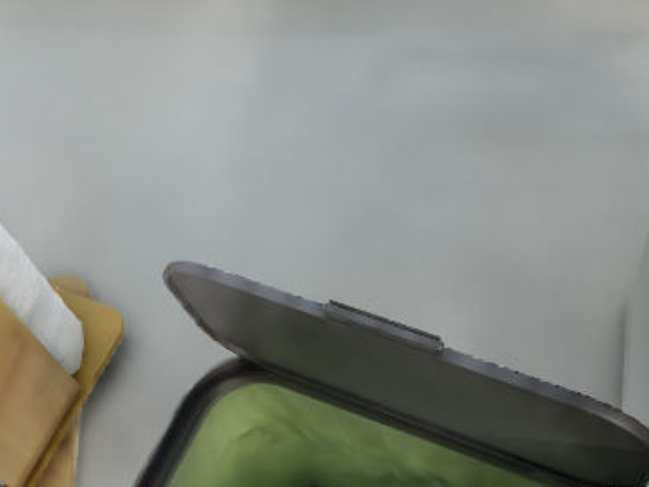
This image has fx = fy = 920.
(1) Looking at this photo, what's the depth of the spot at (82,213) (mm)? Answer in a sentence.
Solution: The distance from the camera to the spot at (82,213) is 873 mm.
(2) How much distance separates the camera from the spot at (471,15) (mm)? Answer in a sentence.
Solution: The estimated depth of the spot at (471,15) from the camera is 939 mm.
(3) How far off is the spot at (166,350) from whoever took this picture (mm)? Answer in a sentence.
Solution: Measured from the camera, the spot at (166,350) is 780 mm away.
(4) Which one is more distant from the lens: the spot at (359,466) or the spot at (65,175)? Answer in a sentence.
Solution: Comparing the spot at (359,466) with the spot at (65,175), the object at greater depth is the spot at (65,175).
(5) Camera distance of the spot at (323,480) (mm)? Answer in a sentence.
Solution: The spot at (323,480) sits 668 mm from the camera.
(6) how far away is the spot at (296,402) from the camera in this shot
Measure in mm. Answer in a sentence.
Solution: The spot at (296,402) appears at a camera distance of 542 mm.
(7) Compute the norm of the vector from the spot at (323,480) to the spot at (82,213). Measure in mm. Answer in a sentence.
Solution: The vector from the spot at (323,480) to the spot at (82,213) has a length of 367 mm.
